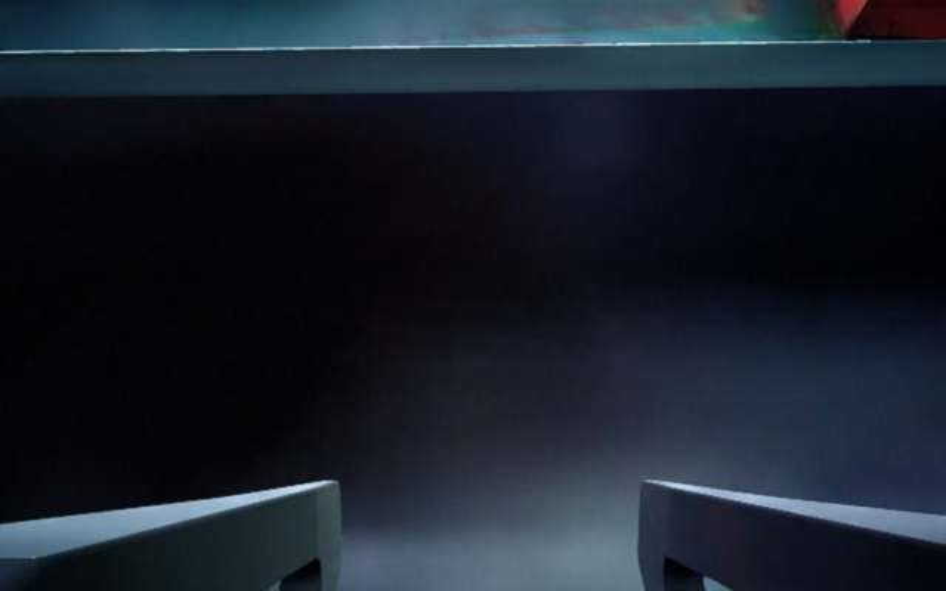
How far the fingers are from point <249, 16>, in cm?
33.6 cm.
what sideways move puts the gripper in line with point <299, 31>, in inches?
Left by 3.7 in.
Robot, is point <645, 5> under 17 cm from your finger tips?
Nope.
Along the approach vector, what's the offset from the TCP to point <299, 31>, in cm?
27.4 cm.
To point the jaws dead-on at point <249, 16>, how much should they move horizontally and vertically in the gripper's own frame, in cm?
Left by 12.2 cm; up by 14.0 cm.
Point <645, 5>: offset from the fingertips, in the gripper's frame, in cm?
Right by 9.0 cm; up by 14.7 cm; forward by 28.7 cm.
